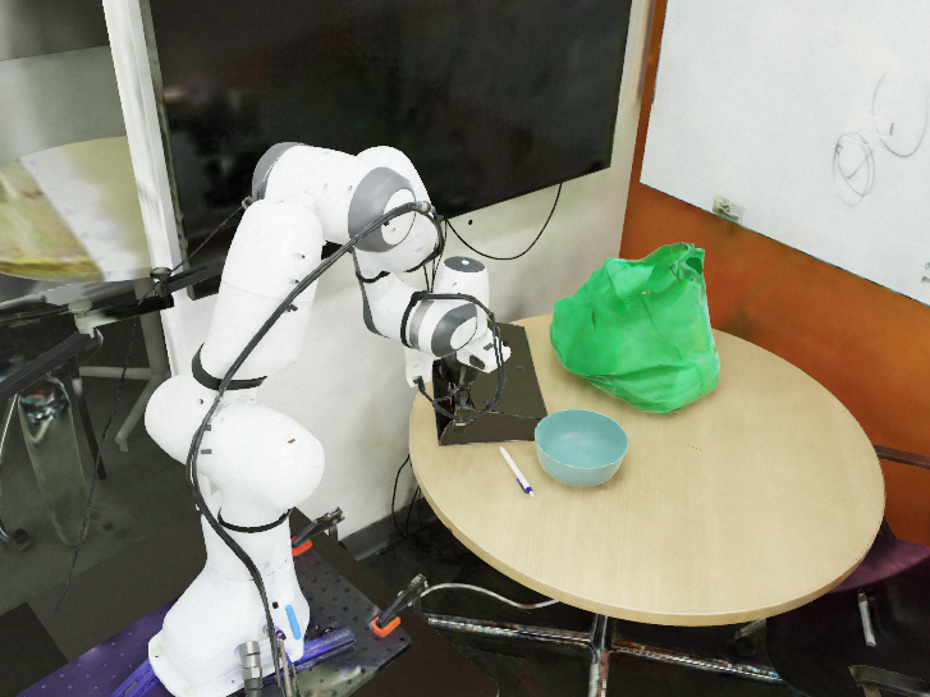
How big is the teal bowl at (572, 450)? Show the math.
Real size ≈ 17.1 cm
Opposite edges: (535, 448), (627, 448)
Size in the image = 627 − 535 = 92 px
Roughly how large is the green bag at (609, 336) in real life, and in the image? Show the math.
Real size ≈ 32.3 cm
Opposite edges: (551, 345), (709, 323)
Size in the image = √((709 − 551)² + (345 − 323)²) = 160 px
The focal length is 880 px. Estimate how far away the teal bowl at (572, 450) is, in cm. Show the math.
Distance = focal length × real size / size in the image = 880 × 17.1 / 92 = 163.6 cm
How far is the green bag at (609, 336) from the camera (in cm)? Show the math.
Distance = focal length × real size / size in the image = 880 × 32.3 / 160 = 177.6 cm
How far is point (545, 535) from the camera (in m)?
1.50
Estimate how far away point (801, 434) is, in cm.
174.2
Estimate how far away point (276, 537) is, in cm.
113.4
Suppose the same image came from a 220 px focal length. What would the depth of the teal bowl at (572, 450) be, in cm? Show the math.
Distance = focal length × real size / size in the image = 220 × 17.1 / 92 = 40.9 cm
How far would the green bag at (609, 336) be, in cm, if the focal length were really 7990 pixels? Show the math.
Distance = focal length × real size / size in the image = 7990 × 32.3 / 160 = 1613.0 cm
